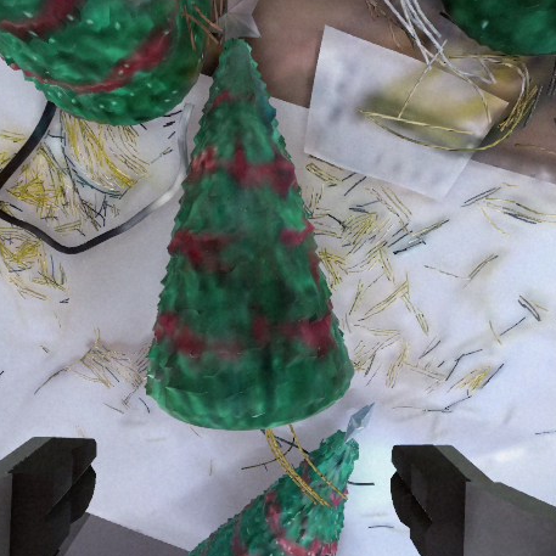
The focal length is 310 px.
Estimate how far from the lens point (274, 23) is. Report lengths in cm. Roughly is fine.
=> Maybe 16 centimeters.
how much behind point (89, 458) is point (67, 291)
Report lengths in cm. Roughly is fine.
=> My estimate is 14 centimeters.
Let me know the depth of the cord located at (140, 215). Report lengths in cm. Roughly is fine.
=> The cord located at (140, 215) sits about 19 centimeters away.
